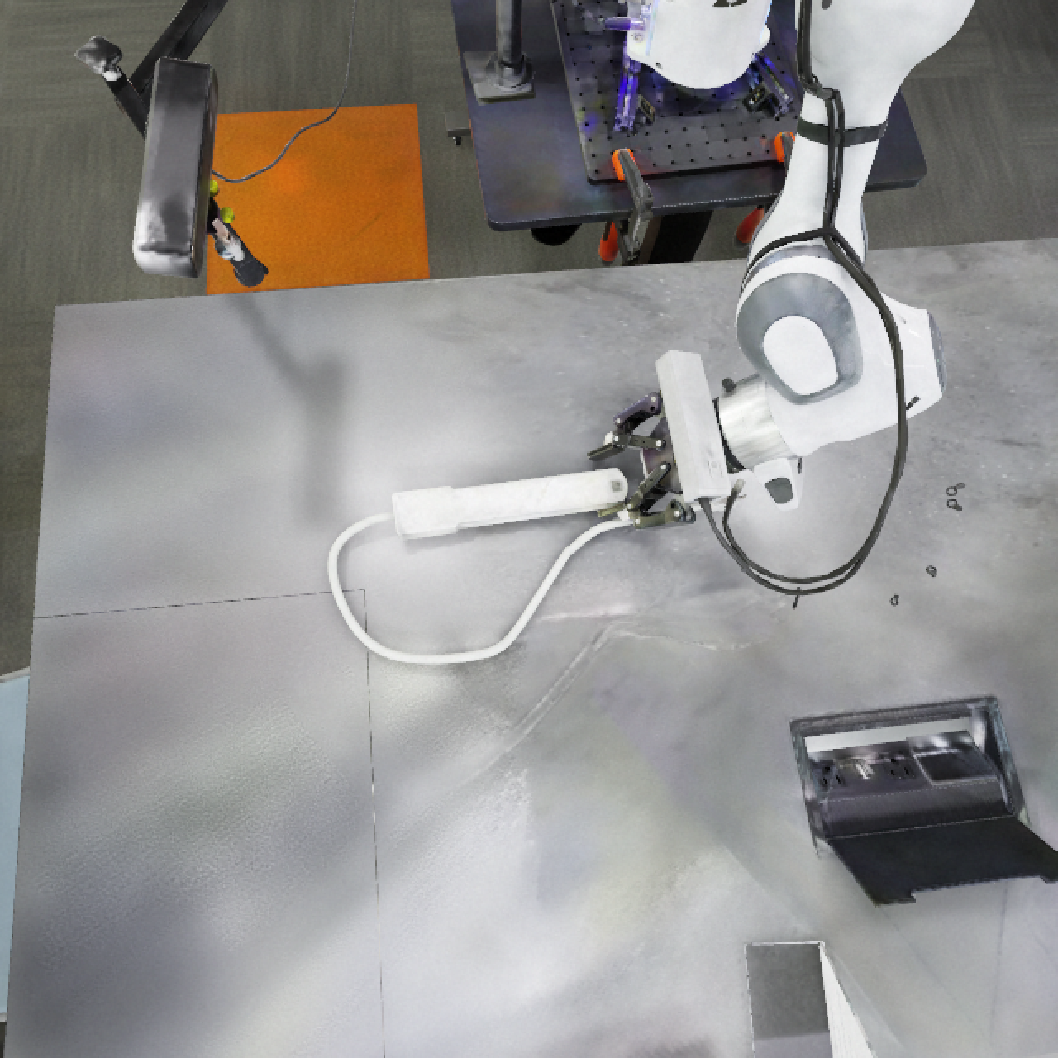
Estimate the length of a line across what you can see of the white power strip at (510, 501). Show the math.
Real size ≈ 25.7 cm
Edges: (395, 516), (627, 486)
Apparent size = √((627 - 395)² + (516 - 486)²) = 234 px
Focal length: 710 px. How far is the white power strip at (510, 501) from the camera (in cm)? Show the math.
Distance from the camera = focal length · real size / apparent size = 710 · 25.7 / 234 = 78.0 cm
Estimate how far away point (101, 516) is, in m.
0.79
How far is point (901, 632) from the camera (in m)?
0.78
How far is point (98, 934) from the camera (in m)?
0.68
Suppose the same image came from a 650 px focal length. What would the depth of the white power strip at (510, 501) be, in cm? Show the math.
Distance from the camera = focal length · real size / apparent size = 650 · 25.7 / 234 = 71.4 cm
